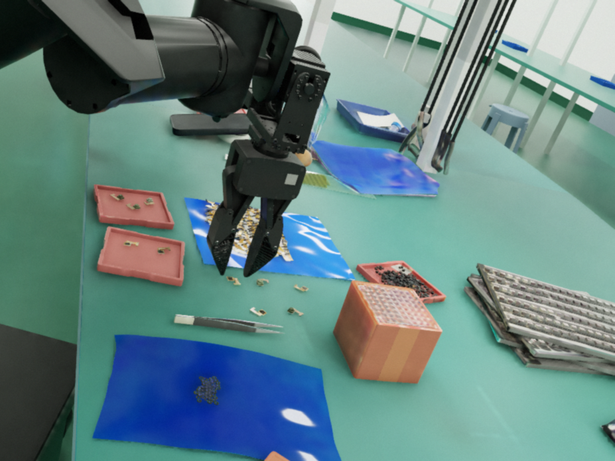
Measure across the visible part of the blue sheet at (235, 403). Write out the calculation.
Real size ≈ 22.1 cm
Edge pixels: (108, 384), (329, 417)
Apparent size = √((329 − 108)² + (417 − 384)²) = 223 px
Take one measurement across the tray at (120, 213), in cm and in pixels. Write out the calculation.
Real size ≈ 10.1 cm
Edge pixels: (97, 203), (168, 211)
Apparent size = √((168 − 97)² + (211 − 203)²) = 71 px
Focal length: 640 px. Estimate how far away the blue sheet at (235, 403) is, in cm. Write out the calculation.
Distance from the camera = focal length × real size ÷ apparent size = 640 × 22.1 ÷ 223 = 63.4 cm
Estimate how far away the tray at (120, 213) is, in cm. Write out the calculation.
Distance from the camera = focal length × real size ÷ apparent size = 640 × 10.1 ÷ 71 = 91.0 cm
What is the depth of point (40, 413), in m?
1.14
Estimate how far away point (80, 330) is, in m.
0.66
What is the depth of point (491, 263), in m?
1.13
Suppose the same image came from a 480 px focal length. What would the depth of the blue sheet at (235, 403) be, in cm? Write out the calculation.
Distance from the camera = focal length × real size ÷ apparent size = 480 × 22.1 ÷ 223 = 47.6 cm
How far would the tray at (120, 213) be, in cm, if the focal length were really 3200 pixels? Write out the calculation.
Distance from the camera = focal length × real size ÷ apparent size = 3200 × 10.1 ÷ 71 = 455.2 cm
